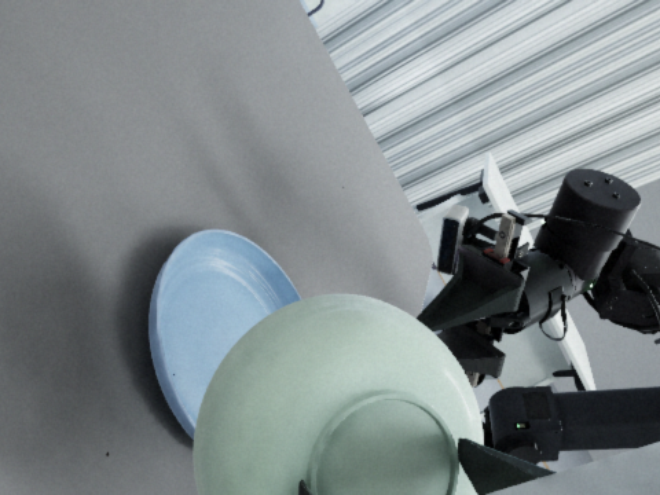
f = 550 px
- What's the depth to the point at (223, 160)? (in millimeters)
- roughly 557 mm
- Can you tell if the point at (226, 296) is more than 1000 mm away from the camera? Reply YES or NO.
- NO
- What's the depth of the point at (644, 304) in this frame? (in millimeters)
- roughly 464 mm
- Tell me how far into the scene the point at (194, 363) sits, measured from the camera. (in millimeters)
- roughly 402 mm
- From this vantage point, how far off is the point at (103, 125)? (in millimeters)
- roughly 427 mm
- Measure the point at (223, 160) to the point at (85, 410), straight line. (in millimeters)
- roughly 301 mm
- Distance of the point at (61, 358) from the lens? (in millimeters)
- roughly 320 mm
